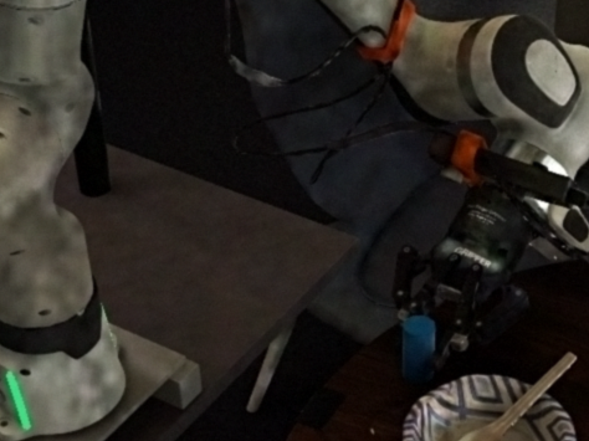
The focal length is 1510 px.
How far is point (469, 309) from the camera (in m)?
1.39
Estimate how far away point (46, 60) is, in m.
1.33
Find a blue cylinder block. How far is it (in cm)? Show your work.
Position in the image: (411, 348)
Opposite edges: (418, 315), (418, 383)
Span in the image = 383 - 315 = 68 px
True span ≈ 6.5 cm
Depth = focal length * true span / span in the image = 1510 * 6.5 / 68 = 144.3 cm
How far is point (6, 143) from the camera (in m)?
1.38
